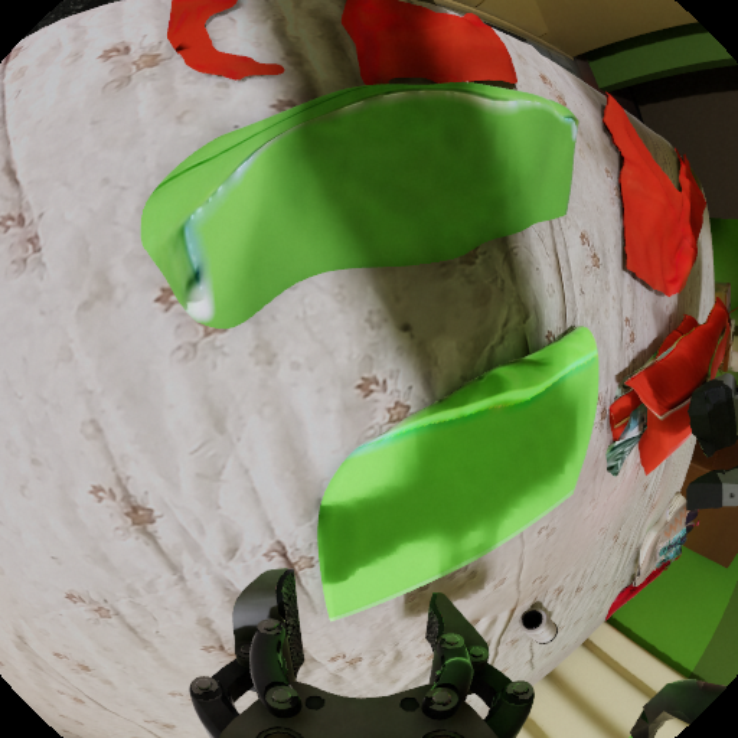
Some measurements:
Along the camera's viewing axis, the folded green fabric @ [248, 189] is 10.7 cm out.
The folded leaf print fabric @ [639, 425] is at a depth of 27.6 cm.
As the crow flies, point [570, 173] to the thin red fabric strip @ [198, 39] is 26.5 cm.
